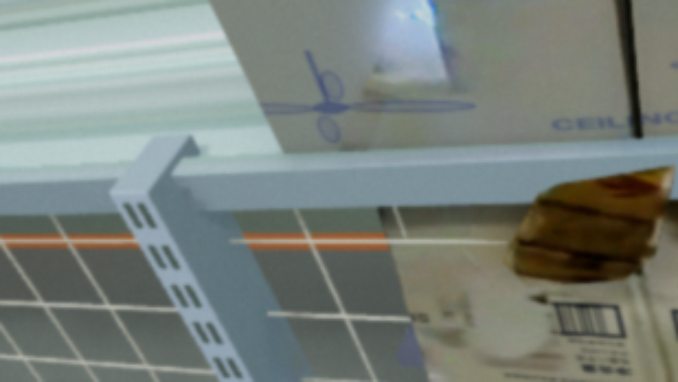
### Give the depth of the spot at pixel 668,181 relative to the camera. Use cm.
48.0

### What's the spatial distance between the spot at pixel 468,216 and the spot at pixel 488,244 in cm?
2.1

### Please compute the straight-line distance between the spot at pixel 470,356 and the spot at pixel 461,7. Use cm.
25.2

